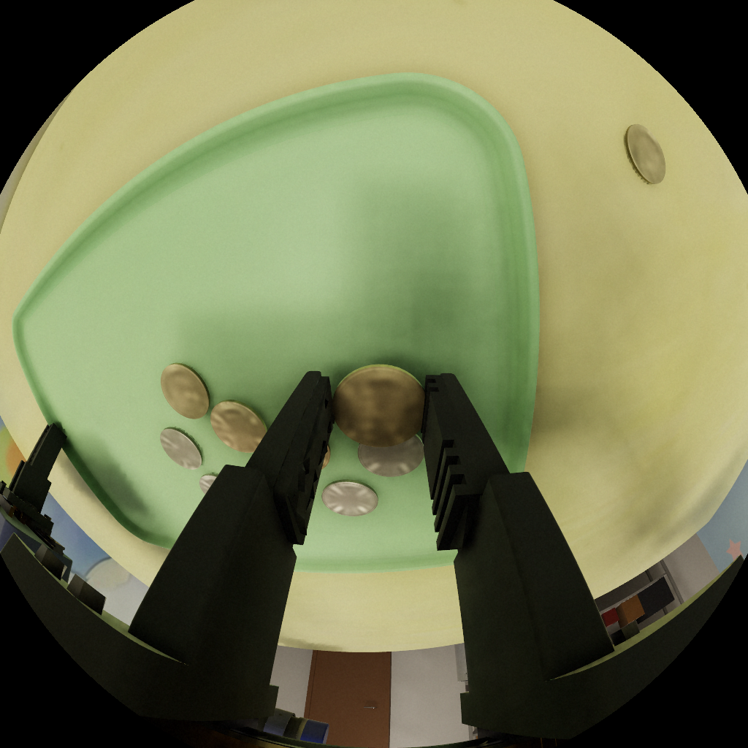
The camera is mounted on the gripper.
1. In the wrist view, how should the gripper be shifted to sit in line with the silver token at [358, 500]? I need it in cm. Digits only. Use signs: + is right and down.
-0.9, +5.9
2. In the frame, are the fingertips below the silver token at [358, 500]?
no
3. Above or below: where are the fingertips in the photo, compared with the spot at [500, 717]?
above
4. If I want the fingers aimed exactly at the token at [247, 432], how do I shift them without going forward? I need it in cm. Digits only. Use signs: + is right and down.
-4.9, +2.5
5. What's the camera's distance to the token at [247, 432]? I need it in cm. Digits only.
9.8
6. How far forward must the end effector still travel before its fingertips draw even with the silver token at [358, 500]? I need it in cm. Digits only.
1.5
